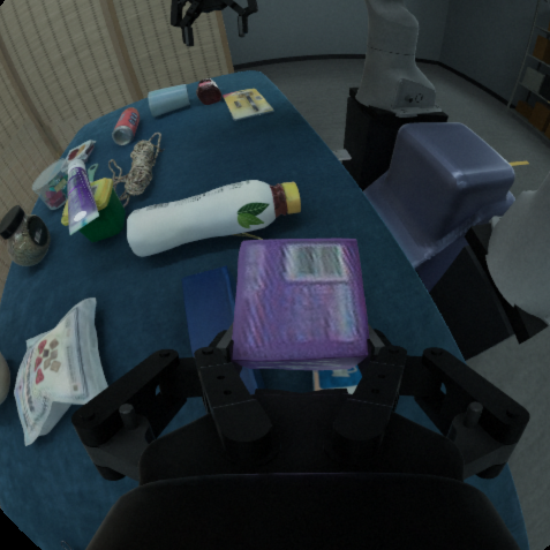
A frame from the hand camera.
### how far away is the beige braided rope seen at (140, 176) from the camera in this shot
About 15.3 inches

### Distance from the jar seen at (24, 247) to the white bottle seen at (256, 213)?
About 16.4 inches

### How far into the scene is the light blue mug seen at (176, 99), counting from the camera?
About 22.2 inches

